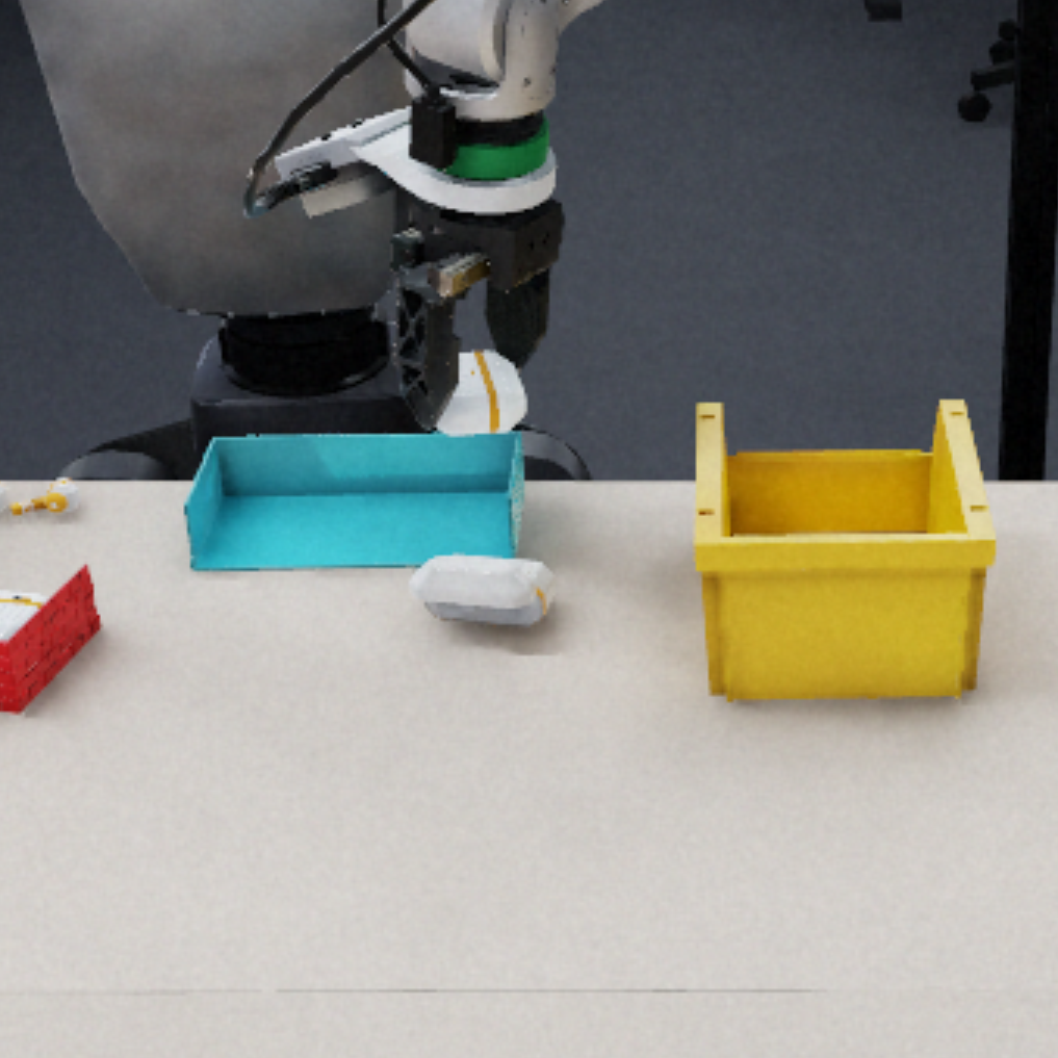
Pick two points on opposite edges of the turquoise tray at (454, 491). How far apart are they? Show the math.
Real size: about 15.4 cm
Edges: (184, 505), (523, 495)
Size in pixels = sqrt((523 - 184)^2 + (505 - 495)^2) = 339 px
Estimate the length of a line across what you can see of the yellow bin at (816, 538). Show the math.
Real size: about 11.9 cm
Edges: (695, 552), (995, 548)
Size in pixels = sqrt((995 - 695)^2 + (552 - 548)^2) = 300 px
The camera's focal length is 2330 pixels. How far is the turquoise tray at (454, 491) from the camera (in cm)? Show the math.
Depth = focal length * real size / size in pixels = 2330 * 15.4 / 339 = 105.8 cm
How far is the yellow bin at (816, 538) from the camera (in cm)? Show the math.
Depth = focal length * real size / size in pixels = 2330 * 11.9 / 300 = 92.4 cm
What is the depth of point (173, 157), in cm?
119.1
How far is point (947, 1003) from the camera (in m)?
0.788
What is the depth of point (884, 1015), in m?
0.782
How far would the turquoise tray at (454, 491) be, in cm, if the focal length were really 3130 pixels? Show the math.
Depth = focal length * real size / size in pixels = 3130 * 15.4 / 339 = 142.2 cm
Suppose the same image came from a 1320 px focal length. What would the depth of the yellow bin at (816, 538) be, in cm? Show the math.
Depth = focal length * real size / size in pixels = 1320 * 11.9 / 300 = 52.4 cm
